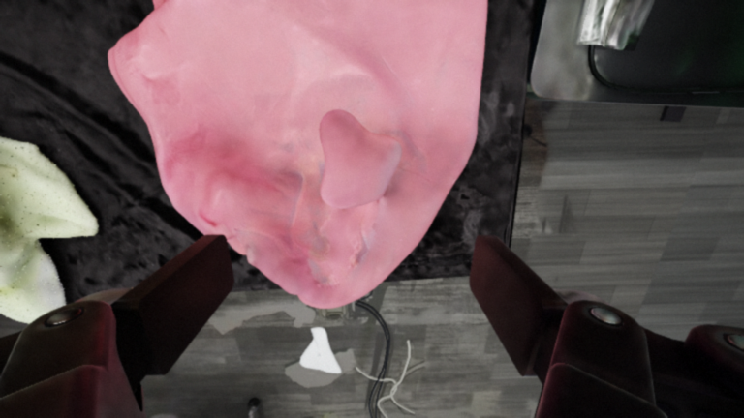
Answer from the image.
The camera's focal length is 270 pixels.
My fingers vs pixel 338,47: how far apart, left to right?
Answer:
left 1.3 cm
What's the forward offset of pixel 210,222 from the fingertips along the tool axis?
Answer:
8.1 cm
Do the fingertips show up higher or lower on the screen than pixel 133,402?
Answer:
higher
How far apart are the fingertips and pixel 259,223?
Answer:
9.9 cm
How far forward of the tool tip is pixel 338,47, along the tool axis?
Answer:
8.7 cm
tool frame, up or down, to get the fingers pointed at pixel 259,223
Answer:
down
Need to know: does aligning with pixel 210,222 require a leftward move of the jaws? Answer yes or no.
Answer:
yes
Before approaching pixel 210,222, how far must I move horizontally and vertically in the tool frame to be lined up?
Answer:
left 10.8 cm and down 2.3 cm
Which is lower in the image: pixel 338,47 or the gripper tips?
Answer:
the gripper tips
